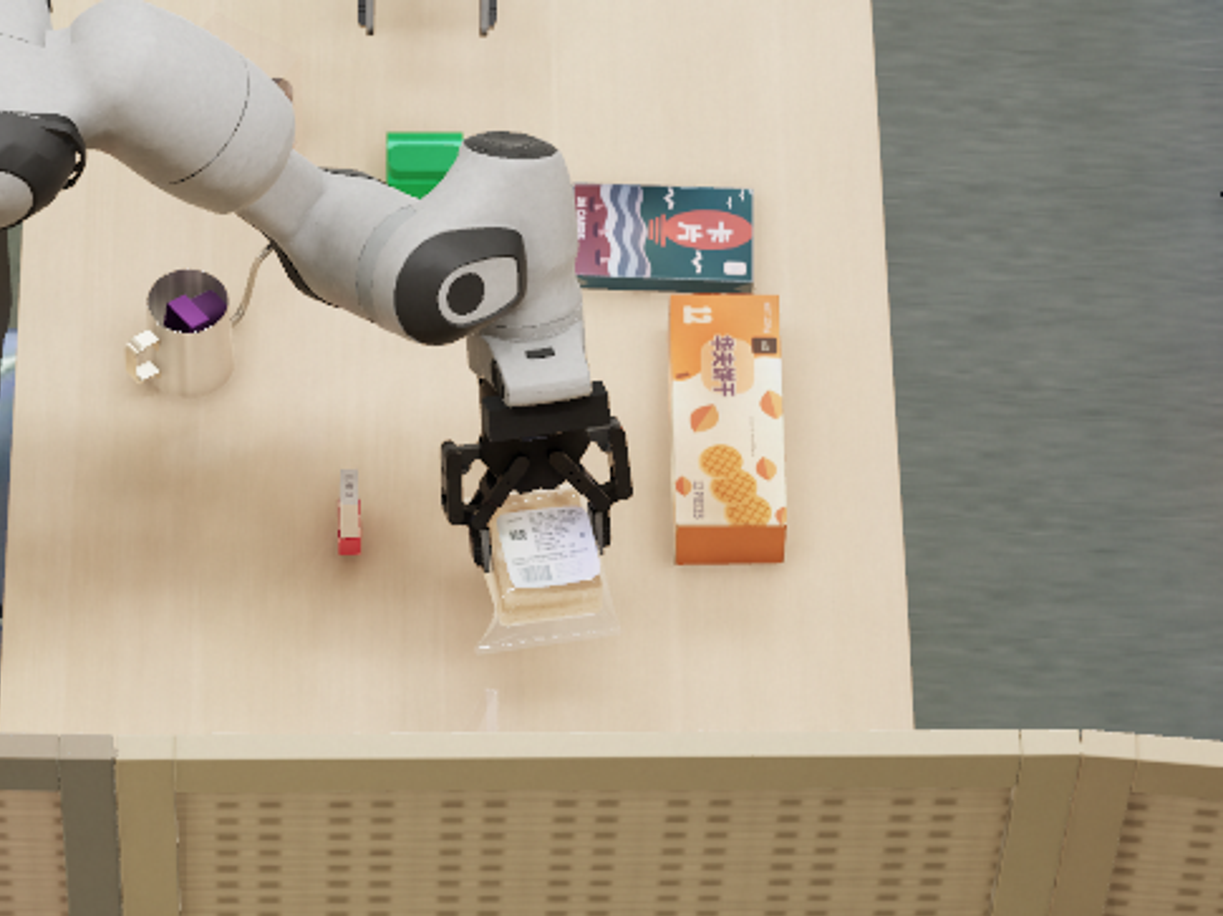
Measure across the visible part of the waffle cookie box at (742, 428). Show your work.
True span ≈ 8.9 cm
Opposite edges: (670, 431), (784, 427)
Span in the image = √((784 − 670)² + (431 − 427)²) = 114 px
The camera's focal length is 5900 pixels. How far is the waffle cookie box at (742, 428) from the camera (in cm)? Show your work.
Distance = focal length × true span ÷ span in the image = 5900 × 8.9 ÷ 114 = 460.6 cm
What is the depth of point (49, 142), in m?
3.99
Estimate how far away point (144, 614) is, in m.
4.55
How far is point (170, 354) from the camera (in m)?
4.64
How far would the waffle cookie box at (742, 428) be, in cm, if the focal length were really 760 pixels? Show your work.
Distance = focal length × true span ÷ span in the image = 760 × 8.9 ÷ 114 = 59.3 cm
